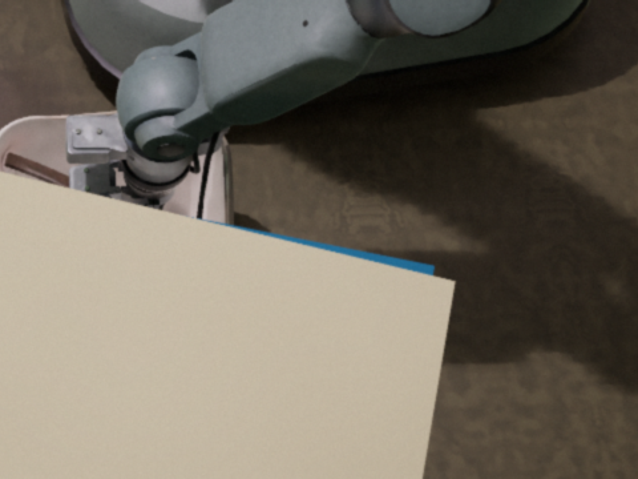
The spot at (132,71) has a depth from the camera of 2.28 m.
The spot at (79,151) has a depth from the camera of 2.33 m.
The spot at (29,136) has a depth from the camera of 2.49 m.
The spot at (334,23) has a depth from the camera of 2.14 m.
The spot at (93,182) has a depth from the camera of 2.43 m.
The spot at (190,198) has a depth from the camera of 2.64 m.
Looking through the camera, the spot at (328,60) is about 2.15 m away.
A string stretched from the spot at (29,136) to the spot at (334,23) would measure 0.47 m.
